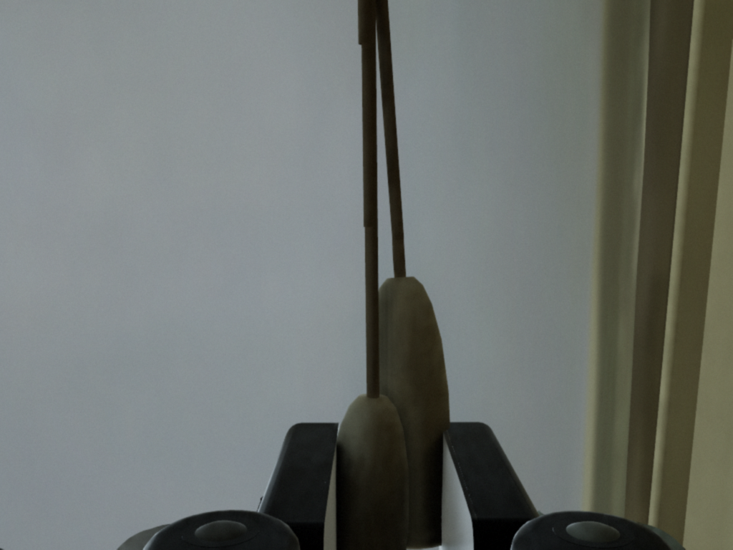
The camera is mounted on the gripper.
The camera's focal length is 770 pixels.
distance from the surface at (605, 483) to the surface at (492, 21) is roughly 9 centimeters
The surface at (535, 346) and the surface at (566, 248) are 2 centimeters apart.
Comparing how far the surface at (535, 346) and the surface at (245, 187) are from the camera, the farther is the surface at (535, 346).
